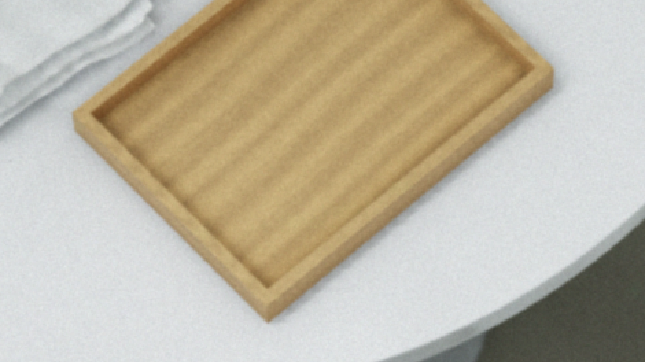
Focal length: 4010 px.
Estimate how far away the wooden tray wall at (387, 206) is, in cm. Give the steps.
True size ≈ 24.1 cm
Opposite edges: (259, 313), (550, 72)
Size in pixels = sqrt((550 - 259)^2 + (313 - 72)^2) = 378 px
Depth = focal length * true size / size in pixels = 4010 * 24.1 / 378 = 255.7 cm
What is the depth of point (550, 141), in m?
2.498
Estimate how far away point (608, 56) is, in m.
2.524
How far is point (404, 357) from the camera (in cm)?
244.5
